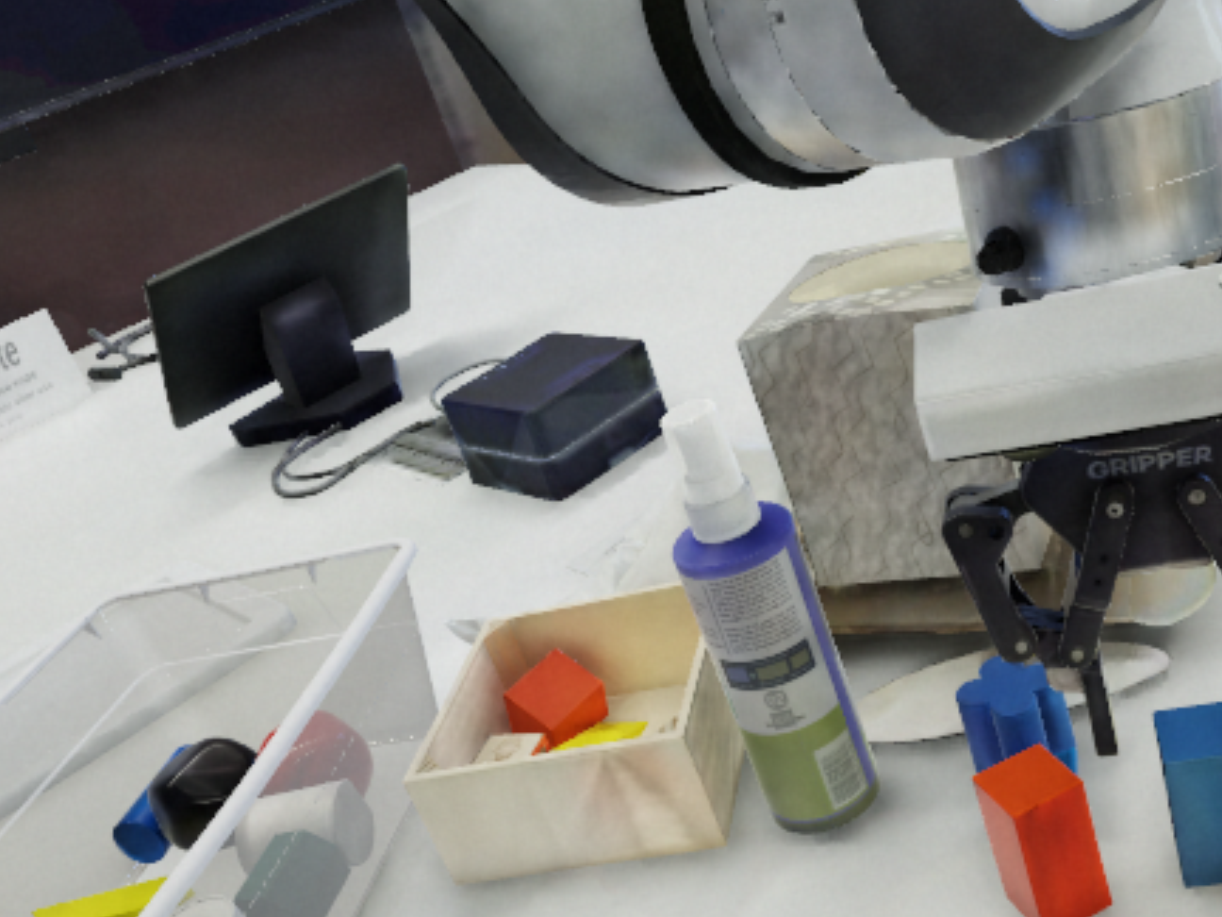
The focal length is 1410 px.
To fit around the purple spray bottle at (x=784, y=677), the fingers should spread 2 inches.
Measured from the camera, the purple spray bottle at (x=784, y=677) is 22 inches away.
